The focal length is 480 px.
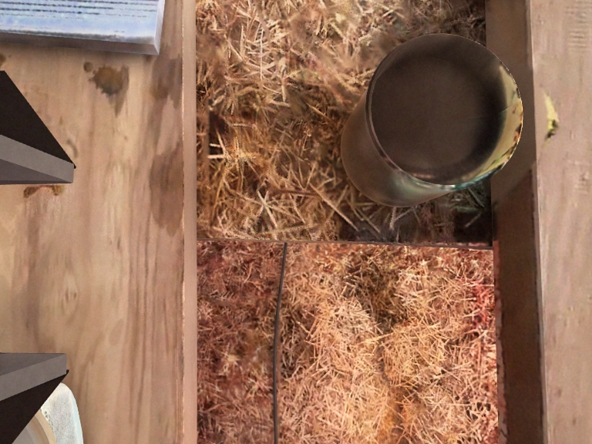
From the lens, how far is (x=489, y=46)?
1.209 ft

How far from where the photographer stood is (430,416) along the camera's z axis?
3.526ft

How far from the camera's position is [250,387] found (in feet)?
3.230

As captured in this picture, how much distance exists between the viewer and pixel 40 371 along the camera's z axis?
0.435 ft

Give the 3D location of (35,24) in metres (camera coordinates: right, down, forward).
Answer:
(-0.153, -0.116, 0.279)

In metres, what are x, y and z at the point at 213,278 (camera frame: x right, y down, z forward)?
(-0.186, 0.127, 1.071)

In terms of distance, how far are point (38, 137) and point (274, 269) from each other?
94.9cm

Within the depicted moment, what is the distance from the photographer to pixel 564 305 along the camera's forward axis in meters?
0.296

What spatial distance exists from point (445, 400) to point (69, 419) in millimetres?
1014

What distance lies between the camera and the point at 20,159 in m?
0.125

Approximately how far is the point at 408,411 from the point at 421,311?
0.229 meters

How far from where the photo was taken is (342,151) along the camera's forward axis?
35.8cm

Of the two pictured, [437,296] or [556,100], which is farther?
[437,296]

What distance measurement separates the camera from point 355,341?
40.37 inches

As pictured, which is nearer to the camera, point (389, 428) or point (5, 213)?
point (5, 213)

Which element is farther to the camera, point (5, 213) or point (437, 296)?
point (437, 296)

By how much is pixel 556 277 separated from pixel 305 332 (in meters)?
0.770
